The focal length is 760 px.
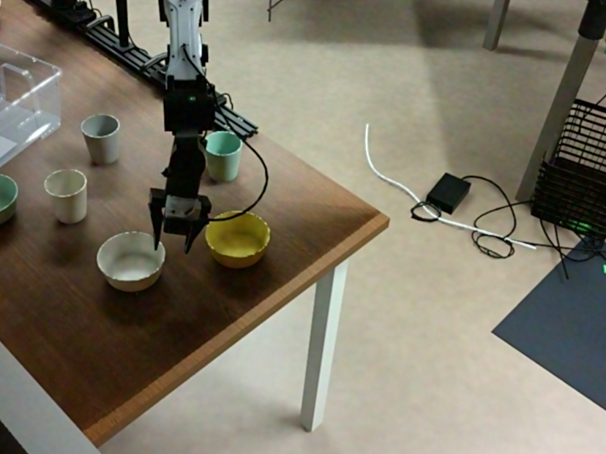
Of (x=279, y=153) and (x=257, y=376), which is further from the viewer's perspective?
(x=257, y=376)

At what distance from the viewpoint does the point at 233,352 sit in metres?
2.169

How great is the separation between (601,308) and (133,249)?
1.578m

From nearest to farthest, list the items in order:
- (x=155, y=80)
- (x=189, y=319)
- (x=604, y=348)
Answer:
(x=189, y=319), (x=155, y=80), (x=604, y=348)

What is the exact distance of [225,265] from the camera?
139.5cm

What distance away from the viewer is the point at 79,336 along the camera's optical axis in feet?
4.181

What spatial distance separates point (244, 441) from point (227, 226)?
0.761m

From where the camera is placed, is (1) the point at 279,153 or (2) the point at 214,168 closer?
(2) the point at 214,168

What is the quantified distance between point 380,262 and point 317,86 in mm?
984

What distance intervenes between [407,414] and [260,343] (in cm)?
45.4

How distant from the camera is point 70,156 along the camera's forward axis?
5.248ft

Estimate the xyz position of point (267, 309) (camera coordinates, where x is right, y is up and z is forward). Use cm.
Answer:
(-6.2, -14.5, 134.4)

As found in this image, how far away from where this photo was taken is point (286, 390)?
209.3 centimetres

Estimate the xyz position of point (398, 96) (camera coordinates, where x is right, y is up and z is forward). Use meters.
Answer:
(0.387, 0.529, 3.116)

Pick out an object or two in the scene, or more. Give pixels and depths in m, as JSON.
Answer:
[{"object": "yellow bowl", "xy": [234, 252], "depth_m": 1.430}, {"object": "light grey cup", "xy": [104, 140], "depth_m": 1.528}, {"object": "white bowl", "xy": [118, 260], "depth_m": 1.395}, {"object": "cream white cup", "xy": [72, 191], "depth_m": 1.473}]

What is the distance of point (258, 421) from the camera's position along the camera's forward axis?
2.020 m

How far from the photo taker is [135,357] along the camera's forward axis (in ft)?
4.113

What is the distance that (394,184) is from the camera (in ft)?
8.958
